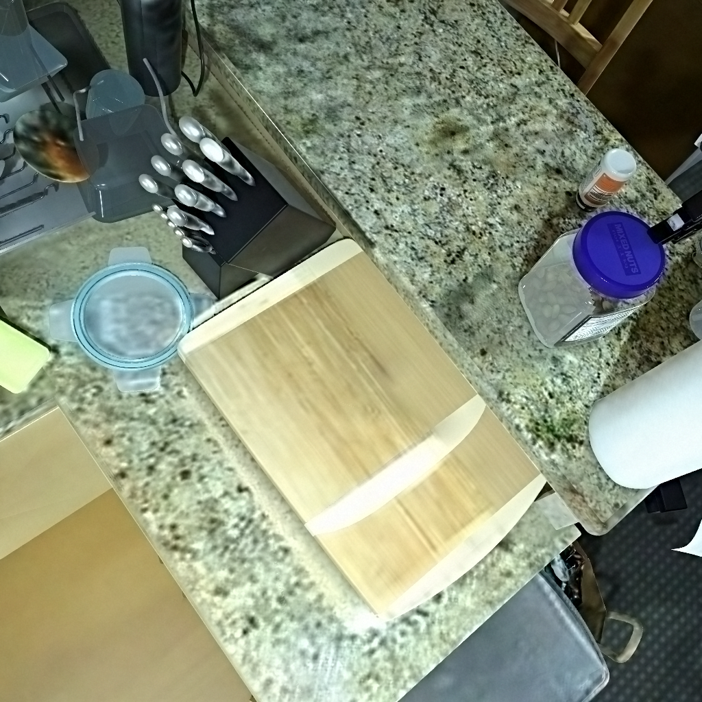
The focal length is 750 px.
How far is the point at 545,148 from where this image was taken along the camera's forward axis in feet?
3.94

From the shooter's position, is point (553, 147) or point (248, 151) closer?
point (248, 151)

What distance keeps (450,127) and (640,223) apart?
0.36m

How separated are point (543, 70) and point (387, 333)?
0.54 meters

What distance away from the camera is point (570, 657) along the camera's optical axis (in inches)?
47.83

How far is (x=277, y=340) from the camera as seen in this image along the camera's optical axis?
3.549 ft

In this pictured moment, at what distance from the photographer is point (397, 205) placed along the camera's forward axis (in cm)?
110.4

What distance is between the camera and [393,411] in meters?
1.08

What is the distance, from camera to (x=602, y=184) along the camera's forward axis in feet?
3.60

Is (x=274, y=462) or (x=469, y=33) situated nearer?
(x=274, y=462)

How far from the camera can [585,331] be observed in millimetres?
1007

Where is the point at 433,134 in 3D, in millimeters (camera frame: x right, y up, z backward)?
(128, 336, -1167)

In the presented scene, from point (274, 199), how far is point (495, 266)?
347 millimetres

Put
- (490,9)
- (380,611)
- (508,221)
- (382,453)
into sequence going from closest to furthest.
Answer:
(380,611)
(382,453)
(508,221)
(490,9)

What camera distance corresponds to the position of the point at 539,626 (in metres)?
1.22

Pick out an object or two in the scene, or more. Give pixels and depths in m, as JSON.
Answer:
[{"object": "knife block", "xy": [275, 218], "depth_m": 0.955}, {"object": "wooden chair", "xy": [599, 59], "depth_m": 1.649}]

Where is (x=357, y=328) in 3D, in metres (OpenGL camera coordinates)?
(0.010, 0.033, -1.114)

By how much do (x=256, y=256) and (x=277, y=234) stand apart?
0.04m
